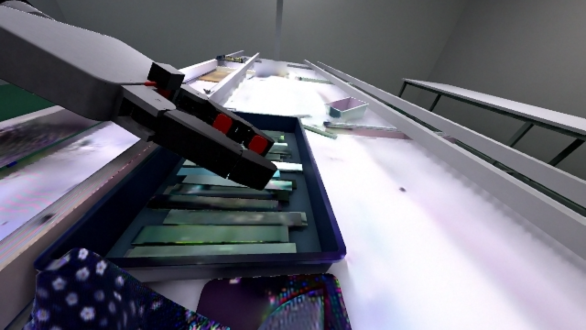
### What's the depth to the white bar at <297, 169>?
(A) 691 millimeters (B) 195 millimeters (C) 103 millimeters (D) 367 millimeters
(D)

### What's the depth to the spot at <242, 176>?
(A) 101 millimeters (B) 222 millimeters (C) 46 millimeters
(B)

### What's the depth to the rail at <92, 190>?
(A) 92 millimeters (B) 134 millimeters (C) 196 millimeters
(C)

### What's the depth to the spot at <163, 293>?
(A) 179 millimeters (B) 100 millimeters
(A)

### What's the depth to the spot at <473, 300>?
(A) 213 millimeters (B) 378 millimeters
(A)

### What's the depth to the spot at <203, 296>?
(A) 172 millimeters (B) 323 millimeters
(A)

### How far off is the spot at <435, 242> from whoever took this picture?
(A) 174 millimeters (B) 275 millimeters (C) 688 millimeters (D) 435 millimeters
(B)

